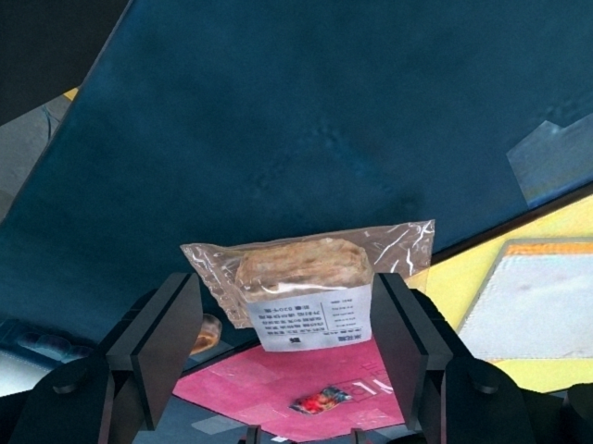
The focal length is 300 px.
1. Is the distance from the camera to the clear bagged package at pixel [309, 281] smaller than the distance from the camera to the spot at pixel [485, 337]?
Yes.
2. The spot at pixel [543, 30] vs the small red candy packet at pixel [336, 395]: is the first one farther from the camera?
No.
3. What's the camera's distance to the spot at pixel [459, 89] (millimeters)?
~133 mm.
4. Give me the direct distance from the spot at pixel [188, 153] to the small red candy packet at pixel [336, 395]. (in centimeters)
~32.2 cm.
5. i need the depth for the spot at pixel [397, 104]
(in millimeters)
~138 mm.
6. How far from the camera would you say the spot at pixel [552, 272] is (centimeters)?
~19.7 cm.
